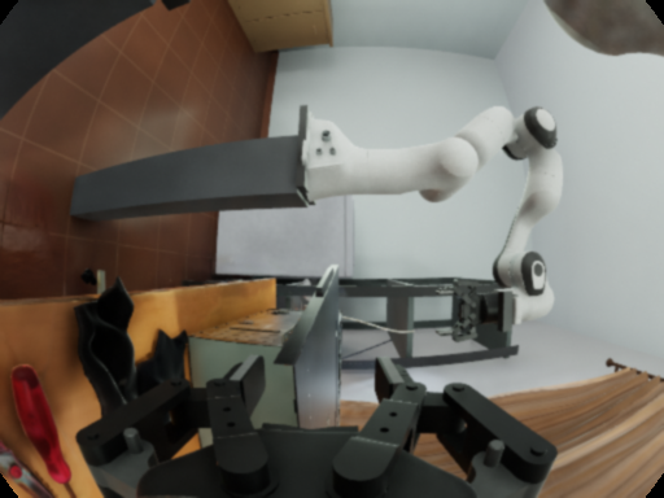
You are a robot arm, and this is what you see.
Q1. Point the gripper at the black rag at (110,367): going by the camera picture, up or down?
A1. down

Q2. Figure out whether the black rag lies left or right of the hand.
A2. left

Q3. How far are the tips of the gripper jaws from the spot at (148,331), in mm?
A3. approximately 220 millimetres

